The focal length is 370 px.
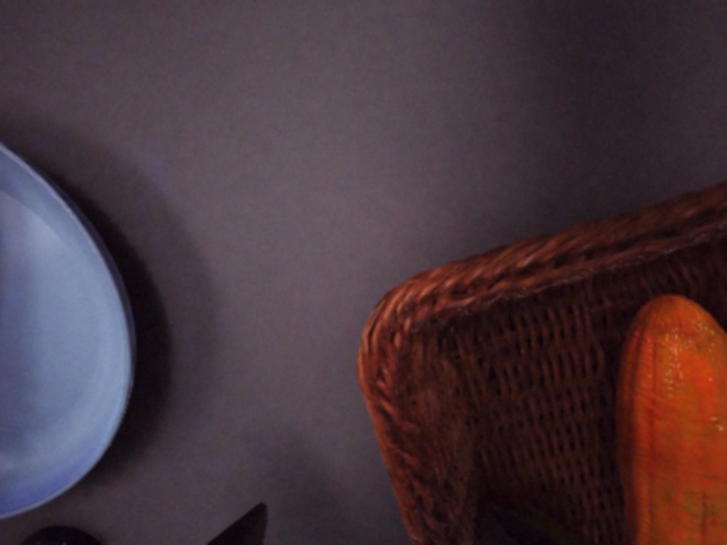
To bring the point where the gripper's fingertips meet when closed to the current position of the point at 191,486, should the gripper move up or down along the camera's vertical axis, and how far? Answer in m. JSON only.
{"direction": "down", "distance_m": 0.048}

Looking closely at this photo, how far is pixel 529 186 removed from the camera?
7.00 inches

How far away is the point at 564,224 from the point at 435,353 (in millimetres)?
90

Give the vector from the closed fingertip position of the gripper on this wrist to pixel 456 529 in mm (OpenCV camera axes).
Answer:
(37, 37, 46)

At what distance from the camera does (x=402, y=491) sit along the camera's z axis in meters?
0.139

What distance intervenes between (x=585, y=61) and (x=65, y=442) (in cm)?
31.3

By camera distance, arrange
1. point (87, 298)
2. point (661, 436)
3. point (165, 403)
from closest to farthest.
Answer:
1. point (661, 436)
2. point (87, 298)
3. point (165, 403)

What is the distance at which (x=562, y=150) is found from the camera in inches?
6.88

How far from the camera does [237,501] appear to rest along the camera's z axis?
211 mm

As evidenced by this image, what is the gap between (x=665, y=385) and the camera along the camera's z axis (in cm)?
14.9

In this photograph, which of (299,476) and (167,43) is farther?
(299,476)

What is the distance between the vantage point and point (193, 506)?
0.692 feet

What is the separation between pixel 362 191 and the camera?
17.5cm

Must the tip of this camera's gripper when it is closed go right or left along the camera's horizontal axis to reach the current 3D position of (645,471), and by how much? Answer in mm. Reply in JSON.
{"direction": "right", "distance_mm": 118}

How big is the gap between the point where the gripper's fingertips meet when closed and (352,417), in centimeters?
8.8

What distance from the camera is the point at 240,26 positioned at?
6.15 inches

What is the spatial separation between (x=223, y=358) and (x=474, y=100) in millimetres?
175

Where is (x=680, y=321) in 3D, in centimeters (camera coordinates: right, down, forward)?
(12.3, 1.9, 14.7)

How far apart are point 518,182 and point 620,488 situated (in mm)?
173

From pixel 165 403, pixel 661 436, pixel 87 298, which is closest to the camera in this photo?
pixel 661 436

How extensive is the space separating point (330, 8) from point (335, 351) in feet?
0.518

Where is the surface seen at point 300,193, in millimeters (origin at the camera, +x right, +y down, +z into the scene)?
(-30, -37, 173)

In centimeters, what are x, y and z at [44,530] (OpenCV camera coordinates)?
(-18.4, 14.9, 20.7)

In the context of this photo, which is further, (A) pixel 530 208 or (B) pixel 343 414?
(B) pixel 343 414

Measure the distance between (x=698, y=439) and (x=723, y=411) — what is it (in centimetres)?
1.4

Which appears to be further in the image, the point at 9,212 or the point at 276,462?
the point at 276,462

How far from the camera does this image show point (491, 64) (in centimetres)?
16.5
